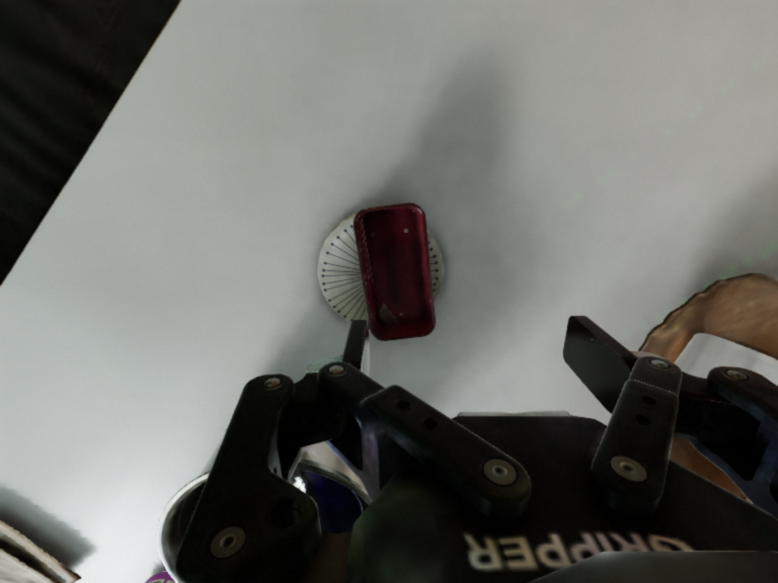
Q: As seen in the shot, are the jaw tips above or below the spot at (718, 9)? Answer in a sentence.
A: In the shot, the jaw tips are below the spot at (718, 9).
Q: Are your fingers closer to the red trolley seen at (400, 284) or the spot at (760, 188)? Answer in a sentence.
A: The red trolley seen at (400, 284) is closer.
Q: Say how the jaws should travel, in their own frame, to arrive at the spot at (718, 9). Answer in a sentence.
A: It's 7.6 inches right, 6.6 inches up and 5.8 inches forward.
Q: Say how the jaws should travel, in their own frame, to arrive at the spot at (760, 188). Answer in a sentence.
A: Using the gripper's own axes, the move from the fingertips to the spot at (760, 188) is 10.4 inches right, 1.9 inches up and 5.8 inches forward.
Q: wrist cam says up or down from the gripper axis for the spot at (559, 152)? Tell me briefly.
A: Up, in its own frame.
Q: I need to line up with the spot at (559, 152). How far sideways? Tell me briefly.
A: 3.9 inches right, more or less.
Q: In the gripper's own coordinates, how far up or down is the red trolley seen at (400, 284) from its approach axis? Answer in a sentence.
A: It's 0.8 inches down.
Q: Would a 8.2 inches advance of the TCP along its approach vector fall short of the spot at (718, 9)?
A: No
